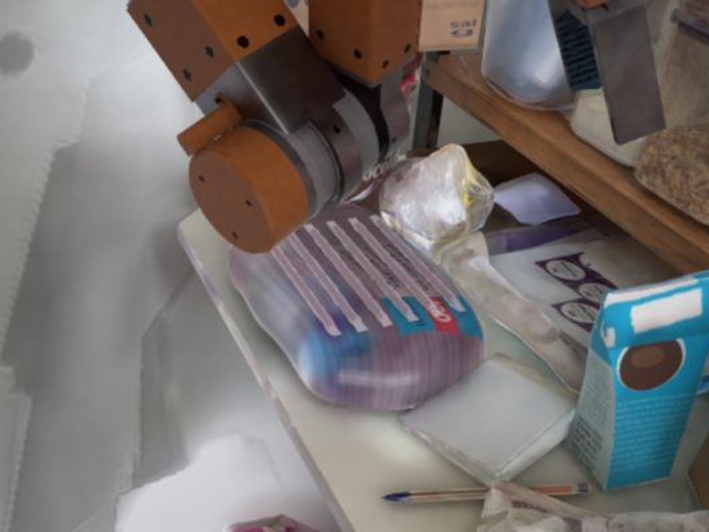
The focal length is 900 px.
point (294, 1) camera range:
74.4 centimetres
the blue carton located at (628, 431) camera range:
61.6 centimetres
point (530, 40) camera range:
85.6 centimetres
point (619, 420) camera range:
60.8 centimetres
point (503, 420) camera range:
65.5 centimetres
